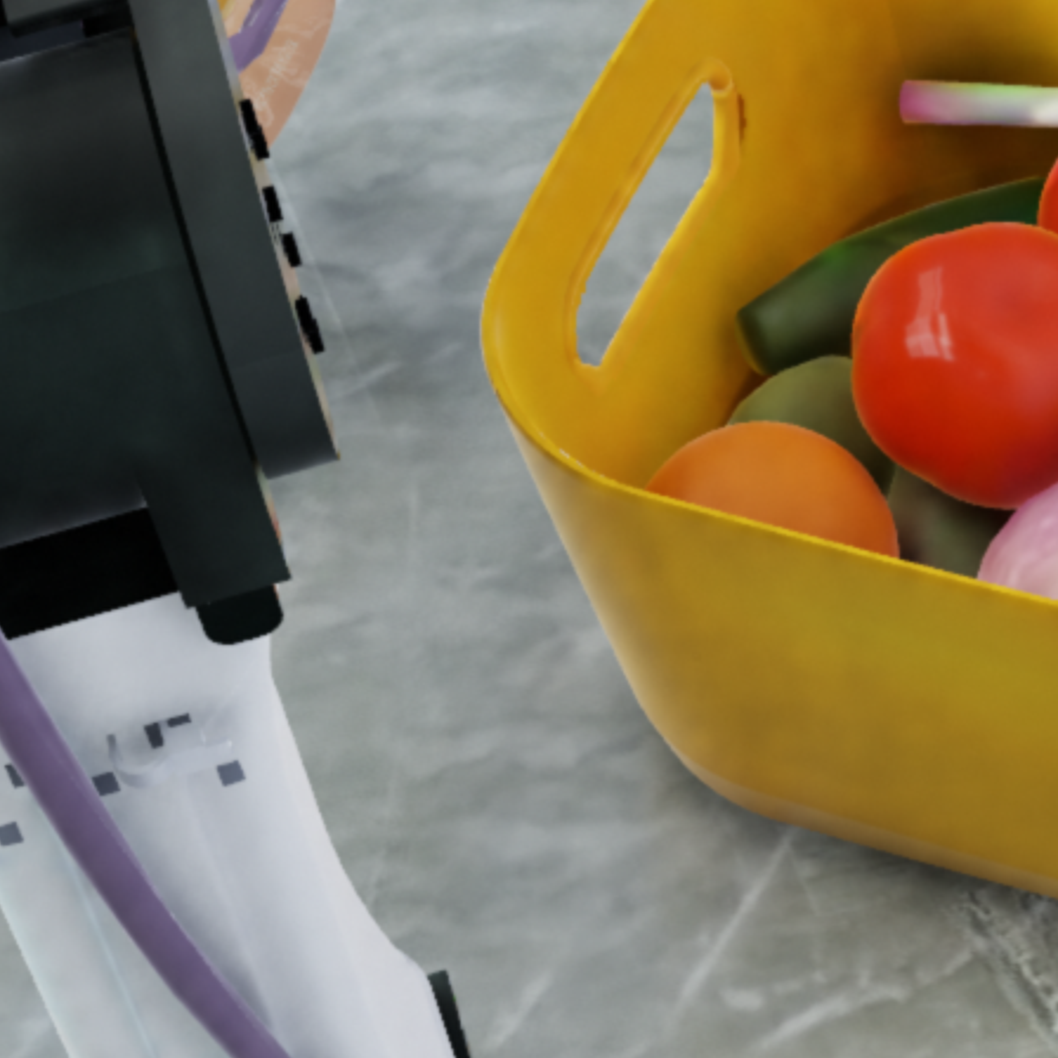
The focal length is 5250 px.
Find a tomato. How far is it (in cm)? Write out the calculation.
Position in the image: (1019, 407)
Edge pixels: (1007, 222), (1007, 510)
Apparent size = 510 − 222 = 288 px
Physical size ≈ 6.1 cm
Depth = focal length × physical size / apparent size = 5250 × 6.1 / 288 = 111.2 cm
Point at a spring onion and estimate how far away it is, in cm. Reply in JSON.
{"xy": [995, 109], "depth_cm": 118.2}
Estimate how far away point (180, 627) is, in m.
0.72
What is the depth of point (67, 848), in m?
0.72
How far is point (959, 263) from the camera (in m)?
1.10
